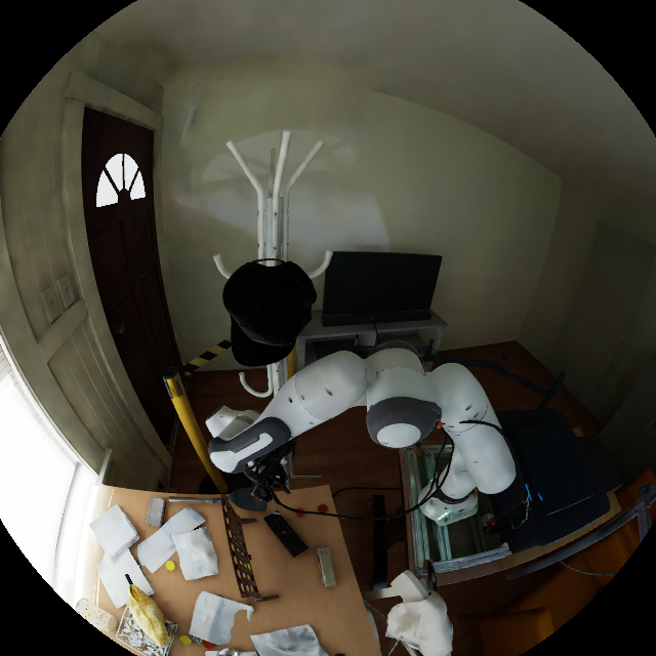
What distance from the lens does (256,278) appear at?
0.47 metres

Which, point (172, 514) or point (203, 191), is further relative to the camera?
point (203, 191)

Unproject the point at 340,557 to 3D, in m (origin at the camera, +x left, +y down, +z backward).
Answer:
(-0.038, 0.675, -0.562)

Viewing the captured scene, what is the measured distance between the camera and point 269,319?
1.585 ft

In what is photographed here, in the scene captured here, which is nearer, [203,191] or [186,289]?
[203,191]

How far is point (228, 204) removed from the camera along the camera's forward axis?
161.0 centimetres

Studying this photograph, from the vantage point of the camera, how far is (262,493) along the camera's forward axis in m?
0.73

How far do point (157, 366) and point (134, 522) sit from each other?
1.19m

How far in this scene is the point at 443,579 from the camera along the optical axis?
1.564 feet

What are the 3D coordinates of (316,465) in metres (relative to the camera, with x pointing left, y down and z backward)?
(0.079, 0.920, -1.579)

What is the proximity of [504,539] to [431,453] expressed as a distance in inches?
18.37

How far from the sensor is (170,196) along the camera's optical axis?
1.46m

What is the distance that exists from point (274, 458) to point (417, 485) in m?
0.52

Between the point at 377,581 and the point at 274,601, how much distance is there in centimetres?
74.8

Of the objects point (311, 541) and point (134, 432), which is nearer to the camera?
point (311, 541)

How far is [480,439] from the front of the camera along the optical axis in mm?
420

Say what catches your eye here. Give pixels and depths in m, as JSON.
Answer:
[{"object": "white cloth", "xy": [435, 603], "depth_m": 0.318}, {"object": "white coat rack", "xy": [279, 210], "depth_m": 0.535}, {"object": "white crumpled sheet", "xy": [229, 605], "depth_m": 0.380}, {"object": "black cap", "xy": [280, 293], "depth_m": 0.475}, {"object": "brown game rack", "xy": [228, 514], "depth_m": 0.461}, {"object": "white paper sheets", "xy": [153, 542], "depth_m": 0.485}]

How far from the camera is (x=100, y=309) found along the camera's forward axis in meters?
0.84
